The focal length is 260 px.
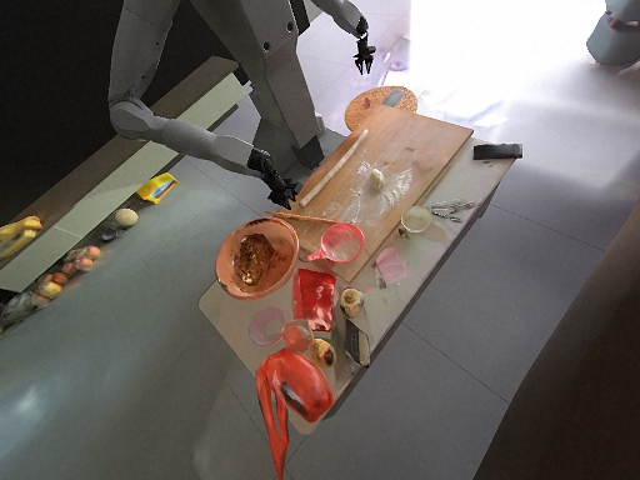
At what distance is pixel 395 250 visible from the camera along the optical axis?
97.6 centimetres

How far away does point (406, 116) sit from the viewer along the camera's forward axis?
4.160 ft

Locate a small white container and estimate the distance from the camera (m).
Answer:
(414, 214), 1.021 m

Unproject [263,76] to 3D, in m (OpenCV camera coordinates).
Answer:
(-0.228, -0.654, 1.052)

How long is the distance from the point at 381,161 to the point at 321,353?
0.837 metres

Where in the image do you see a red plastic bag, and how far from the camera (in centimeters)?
(284, 375), 77.9 centimeters

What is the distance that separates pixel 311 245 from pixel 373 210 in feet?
0.946

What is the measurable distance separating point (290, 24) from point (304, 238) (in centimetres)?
81.0

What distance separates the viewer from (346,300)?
90.8 centimetres

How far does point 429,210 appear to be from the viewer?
3.193 ft

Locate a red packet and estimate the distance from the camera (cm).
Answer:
(310, 285), 99.2 cm

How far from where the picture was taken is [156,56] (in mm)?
818

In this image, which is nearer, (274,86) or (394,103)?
(274,86)

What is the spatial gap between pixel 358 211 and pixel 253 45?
71.5cm

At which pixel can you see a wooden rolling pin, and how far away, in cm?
[303, 219], 112.6 cm

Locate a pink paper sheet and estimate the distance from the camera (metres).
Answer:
(384, 263), 0.966 metres

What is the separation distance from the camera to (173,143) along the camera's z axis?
33.59 inches

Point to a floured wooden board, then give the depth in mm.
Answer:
(396,153), 1179 mm

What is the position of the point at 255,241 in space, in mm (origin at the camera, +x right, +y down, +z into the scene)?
(-271, 8, 1106)

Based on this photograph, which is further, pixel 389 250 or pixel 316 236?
pixel 316 236

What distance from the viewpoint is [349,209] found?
110.8 centimetres

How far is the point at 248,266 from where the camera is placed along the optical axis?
1052 millimetres

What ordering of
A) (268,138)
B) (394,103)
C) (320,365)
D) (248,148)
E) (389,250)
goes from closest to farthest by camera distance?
(320,365), (248,148), (389,250), (268,138), (394,103)
